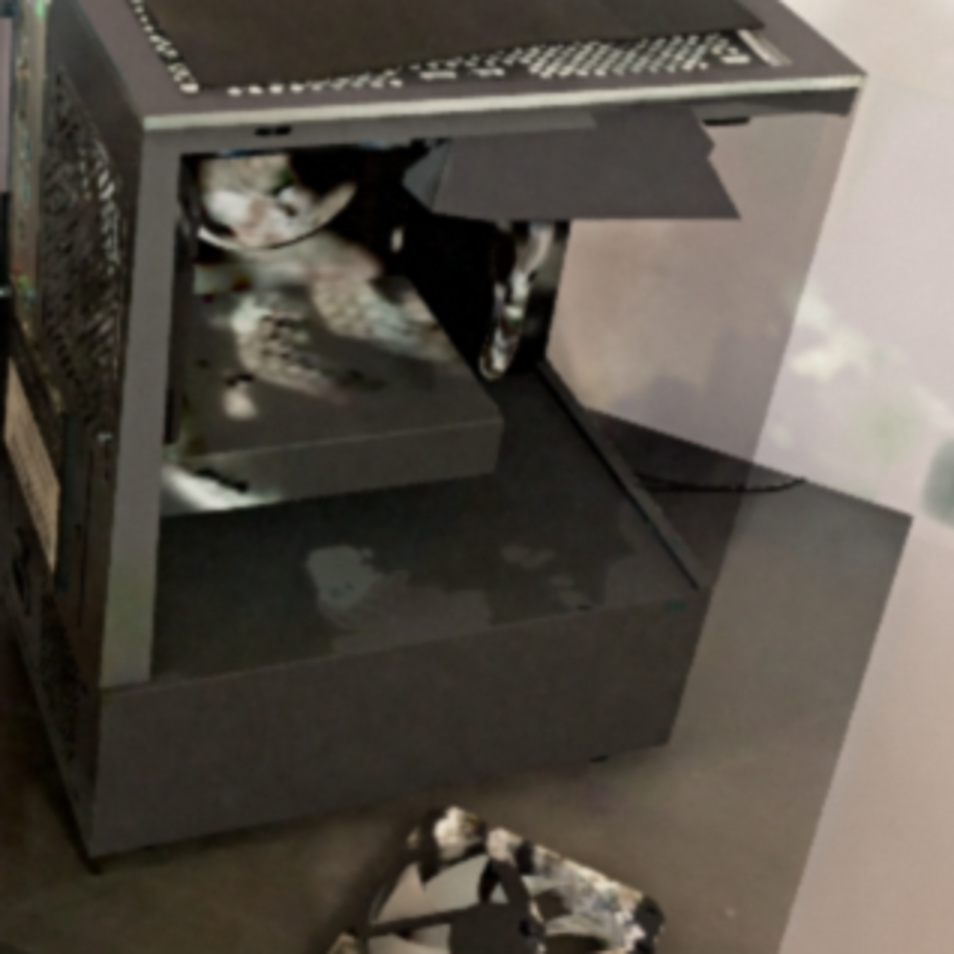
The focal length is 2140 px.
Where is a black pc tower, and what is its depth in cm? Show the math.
Location: (331, 583)
Opposite edges: (0, 369), (782, 361)
Span in the image = sqrt((782 - 0)**2 + (369 - 361)**2) = 782 px
Actual span ~ 35.4 cm
Distance from the camera = focal length * actual span / span in the image = 2140 * 35.4 / 782 = 96.9 cm
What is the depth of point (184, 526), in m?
0.99
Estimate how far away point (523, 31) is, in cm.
82.6
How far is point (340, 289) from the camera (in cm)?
103.2
